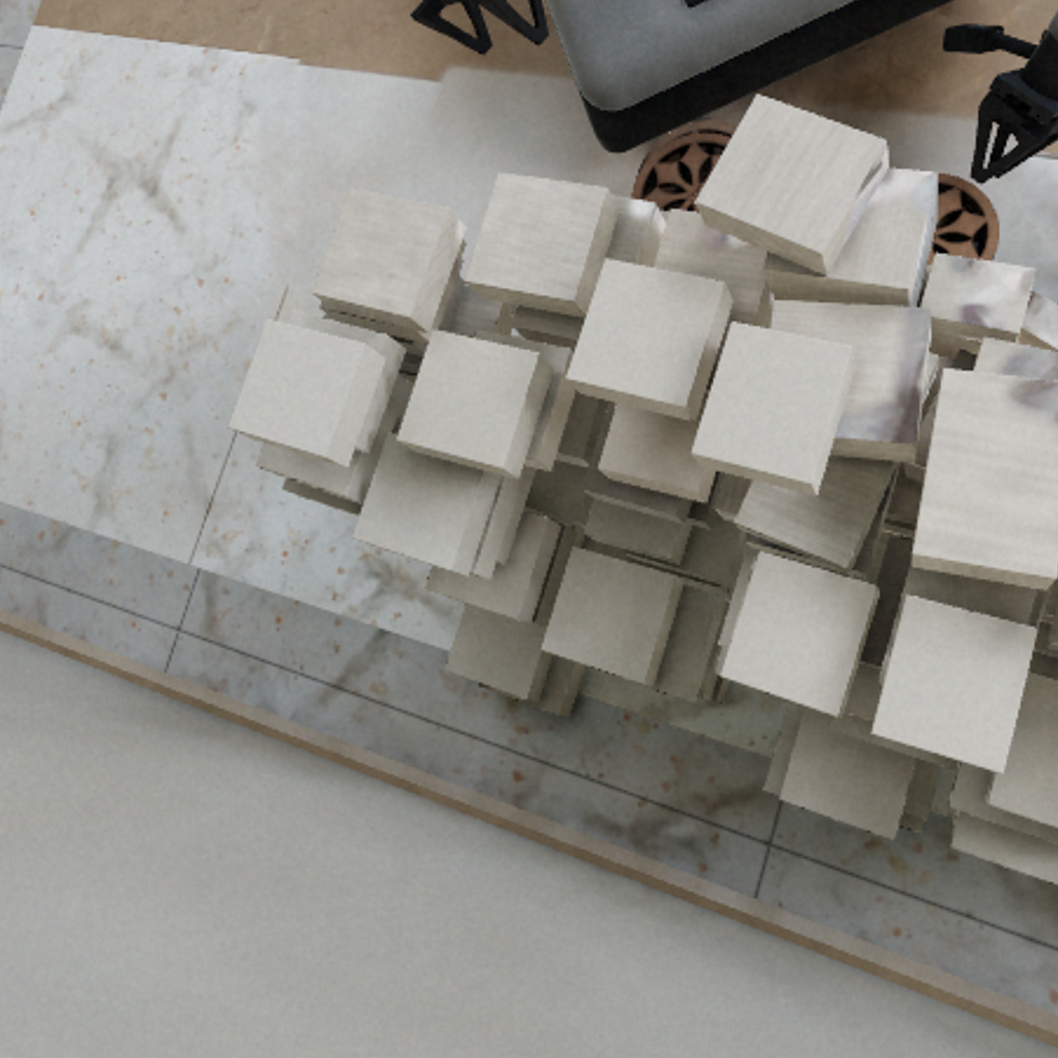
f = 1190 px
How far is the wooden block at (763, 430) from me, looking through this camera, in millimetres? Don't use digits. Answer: eight hundred twenty-four millimetres
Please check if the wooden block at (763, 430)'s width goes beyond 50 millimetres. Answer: yes
